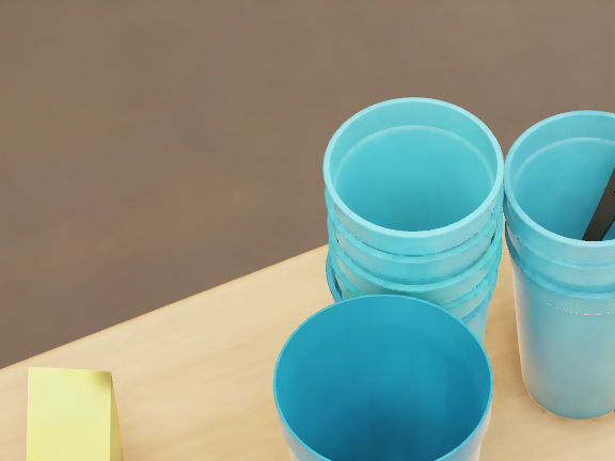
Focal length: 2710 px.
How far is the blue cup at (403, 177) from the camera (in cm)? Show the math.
Physical size ≈ 7.5 cm
Opposite edges: (323, 177), (502, 177)
Size in the image = 502 - 323 = 179 px
Depth = focal length · physical size / size in the image = 2710 · 7.5 / 179 = 113.5 cm
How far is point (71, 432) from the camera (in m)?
1.21
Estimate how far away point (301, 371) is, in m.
1.15
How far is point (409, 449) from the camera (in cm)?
121.6
